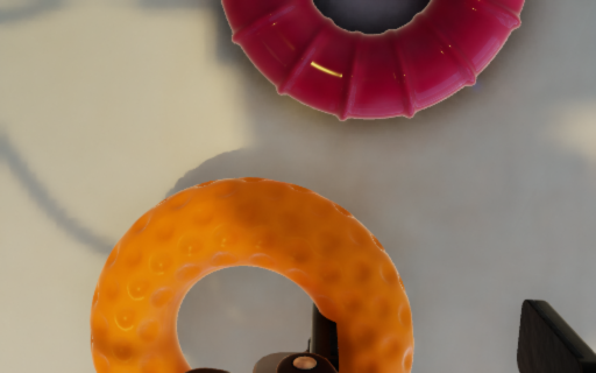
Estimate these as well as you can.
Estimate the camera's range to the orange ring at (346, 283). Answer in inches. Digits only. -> 5.5
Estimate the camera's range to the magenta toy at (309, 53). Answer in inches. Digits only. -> 6.6
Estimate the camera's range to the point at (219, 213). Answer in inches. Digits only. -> 5.6
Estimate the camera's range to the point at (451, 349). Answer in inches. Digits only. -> 8.3
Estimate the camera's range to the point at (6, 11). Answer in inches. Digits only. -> 7.5
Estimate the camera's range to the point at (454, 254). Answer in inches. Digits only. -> 8.0
